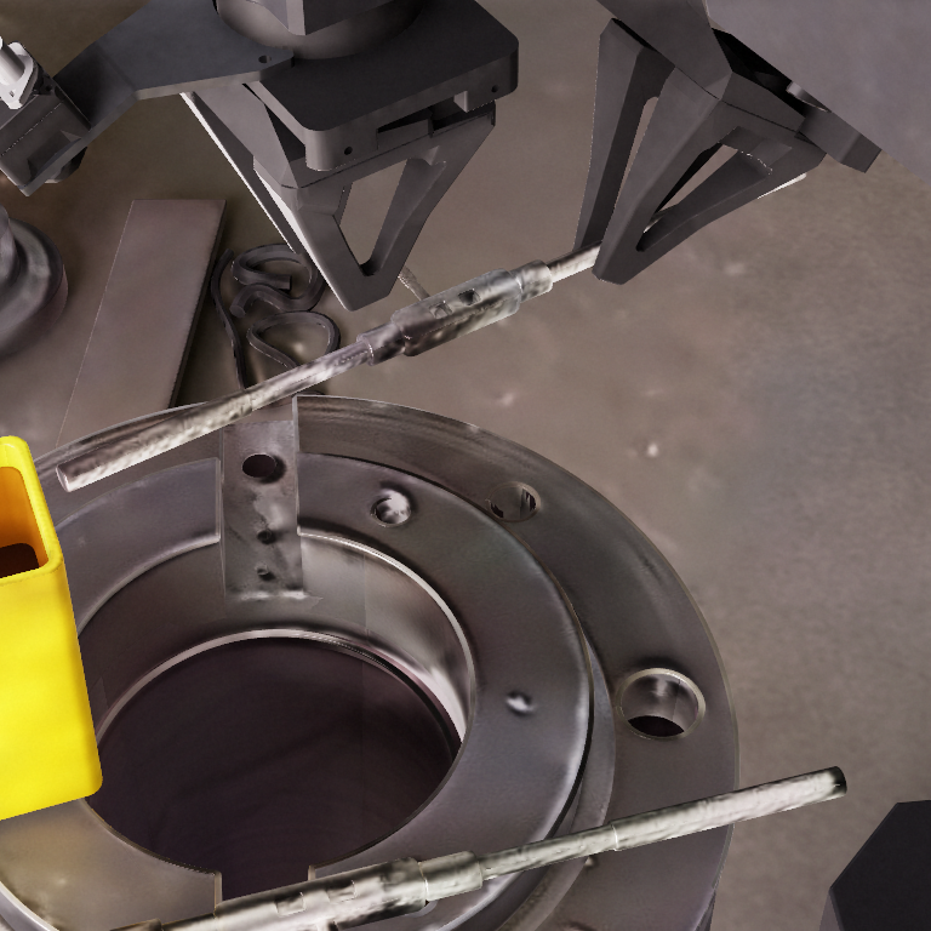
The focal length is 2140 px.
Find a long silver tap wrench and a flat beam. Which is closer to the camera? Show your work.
Long silver tap wrench: at (452, 874), depth: about 56.9 cm
Flat beam: at (166, 276), depth: about 218.7 cm
Compare the depths: 56.9 < 218.7
Answer: long silver tap wrench
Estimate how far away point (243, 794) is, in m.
0.761
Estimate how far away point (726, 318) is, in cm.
214.3
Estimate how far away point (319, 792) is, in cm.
76.2
